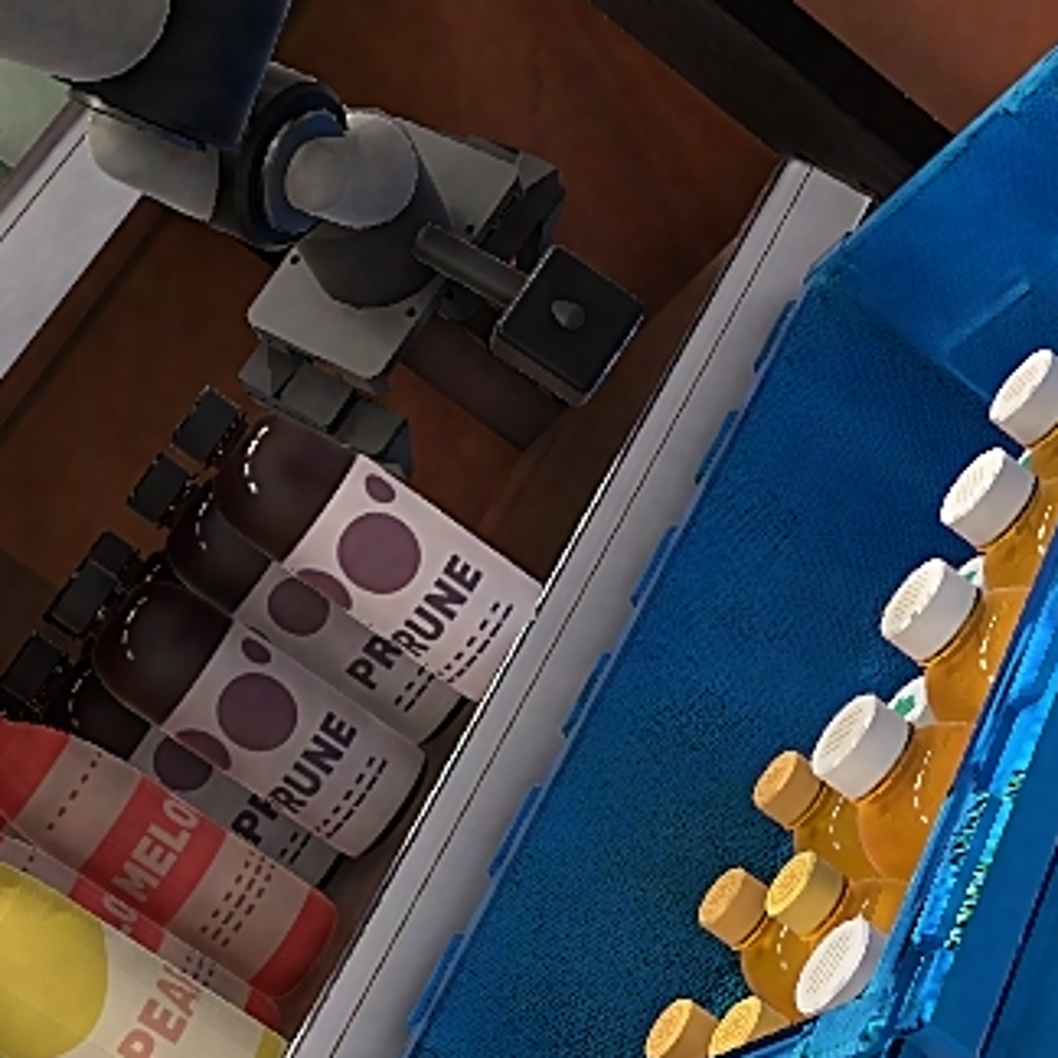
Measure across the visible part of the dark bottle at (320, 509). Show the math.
True size ≈ 18.2 cm
Opposite edges: (186, 414), (512, 645)
Apparent size = √((512 − 186)² + (645 − 414)²) = 400 px
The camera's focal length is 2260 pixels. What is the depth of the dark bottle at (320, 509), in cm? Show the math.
Distance = focal length × true size / apparent size = 2260 × 18.2 / 400 = 102.8 cm
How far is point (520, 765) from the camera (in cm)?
102.5
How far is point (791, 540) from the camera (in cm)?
109.2
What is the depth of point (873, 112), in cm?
120.8
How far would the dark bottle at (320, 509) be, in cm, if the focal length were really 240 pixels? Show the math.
Distance = focal length × true size / apparent size = 240 × 18.2 / 400 = 10.9 cm
